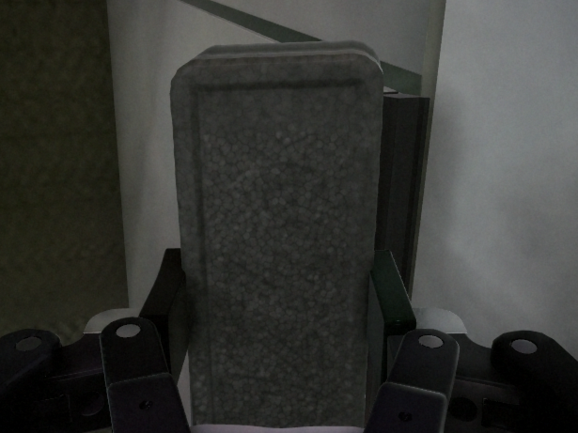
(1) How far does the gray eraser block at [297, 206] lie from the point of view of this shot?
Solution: 16.0cm
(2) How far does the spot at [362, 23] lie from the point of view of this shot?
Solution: 25.6cm
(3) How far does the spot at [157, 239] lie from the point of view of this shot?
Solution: 80.6cm
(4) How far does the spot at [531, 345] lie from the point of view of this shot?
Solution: 13.2cm
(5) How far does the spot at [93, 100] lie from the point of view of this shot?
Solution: 106.0cm
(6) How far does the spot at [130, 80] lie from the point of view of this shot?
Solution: 87.0cm
